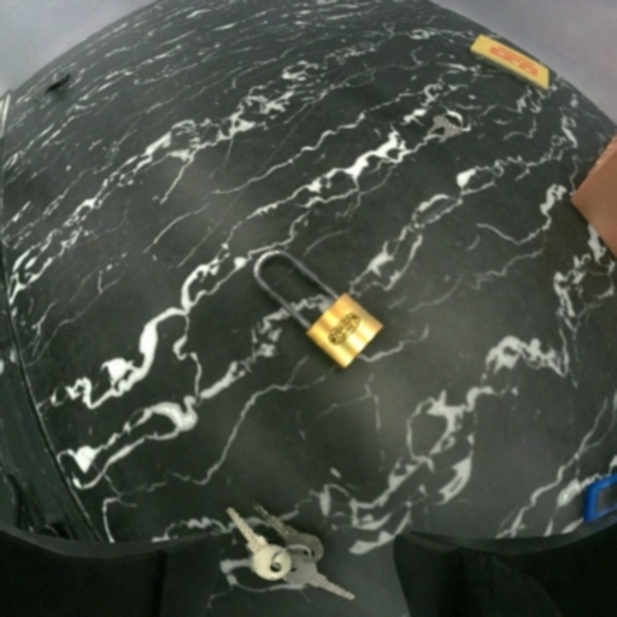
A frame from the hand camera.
What distance is the long shackle brass padlock seen at (346, 321) from the camera at?
A. 245 mm
B. 152 mm
B.
What distance is the surface at (436, 117) from the camera at?
A. 211 mm
B. 113 mm
C. 61 mm
D. 33 mm
A.
What distance is the surface at (83, 134) from the camera at?
A. 120 mm
B. 62 mm
C. 232 mm
D. 32 mm
C.
What distance is the surface at (75, 112) from the camera at?
A. 114 mm
B. 251 mm
B.
What distance is the surface at (369, 103) from the camera at?
A. 219 mm
B. 129 mm
A.
What distance is the surface at (319, 262) from the camera at?
A. 175 mm
B. 97 mm
C. 315 mm
A.
what depth is the surface at (388, 193) at
A. 189 mm
B. 48 mm
C. 375 mm
D. 95 mm
A.
How much distance separates the camera from the surface at (113, 27)?
A. 358 mm
B. 204 mm
C. 116 mm
D. 630 mm
A.
